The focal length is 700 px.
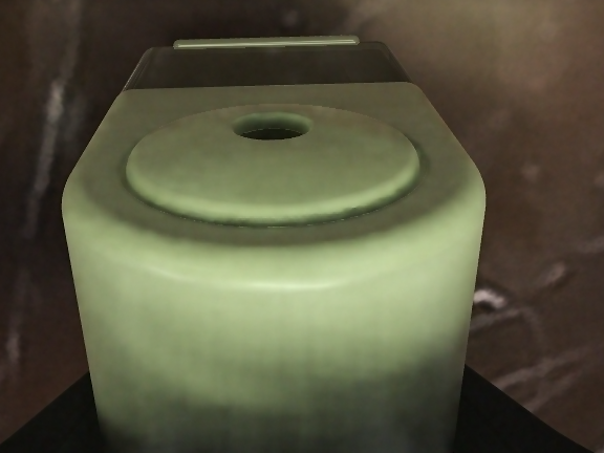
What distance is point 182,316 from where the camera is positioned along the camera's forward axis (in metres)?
0.062

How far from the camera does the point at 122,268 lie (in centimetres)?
6.3

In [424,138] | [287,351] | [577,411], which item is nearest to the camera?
[287,351]

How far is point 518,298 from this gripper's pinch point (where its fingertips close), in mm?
98

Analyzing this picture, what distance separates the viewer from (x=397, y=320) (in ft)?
0.214

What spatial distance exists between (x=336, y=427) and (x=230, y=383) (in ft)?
0.038

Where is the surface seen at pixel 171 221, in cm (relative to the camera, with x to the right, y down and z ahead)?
(-1.2, 0.0, 6.5)

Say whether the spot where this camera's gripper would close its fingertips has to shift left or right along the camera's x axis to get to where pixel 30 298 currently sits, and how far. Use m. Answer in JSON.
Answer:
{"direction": "left", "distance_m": 0.067}

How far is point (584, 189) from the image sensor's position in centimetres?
17.6

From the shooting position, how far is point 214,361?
2.51 inches

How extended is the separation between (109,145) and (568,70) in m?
0.117

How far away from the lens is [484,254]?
0.602 ft

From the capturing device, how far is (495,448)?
8.1cm

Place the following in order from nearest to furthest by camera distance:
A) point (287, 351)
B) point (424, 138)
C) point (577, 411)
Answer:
1. point (287, 351)
2. point (424, 138)
3. point (577, 411)

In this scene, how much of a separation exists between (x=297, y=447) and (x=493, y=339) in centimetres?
14.0

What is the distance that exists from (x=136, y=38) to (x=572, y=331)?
5.45 inches

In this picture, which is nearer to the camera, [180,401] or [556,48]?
[180,401]

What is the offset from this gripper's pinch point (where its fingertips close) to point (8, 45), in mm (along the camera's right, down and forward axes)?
(-60, -65, 36)

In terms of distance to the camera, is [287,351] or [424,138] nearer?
[287,351]

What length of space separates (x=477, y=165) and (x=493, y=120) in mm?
12

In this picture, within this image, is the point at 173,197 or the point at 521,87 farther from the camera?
the point at 521,87

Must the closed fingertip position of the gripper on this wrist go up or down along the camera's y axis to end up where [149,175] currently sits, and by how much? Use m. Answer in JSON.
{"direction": "up", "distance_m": 0.030}

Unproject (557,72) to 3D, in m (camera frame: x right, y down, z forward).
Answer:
(0.058, -0.035, 0.162)

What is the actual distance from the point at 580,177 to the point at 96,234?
0.140m

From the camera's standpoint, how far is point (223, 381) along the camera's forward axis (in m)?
0.065

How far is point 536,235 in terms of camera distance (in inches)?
7.16

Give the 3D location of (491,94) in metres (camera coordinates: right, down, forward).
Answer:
(0.043, -0.030, 0.163)
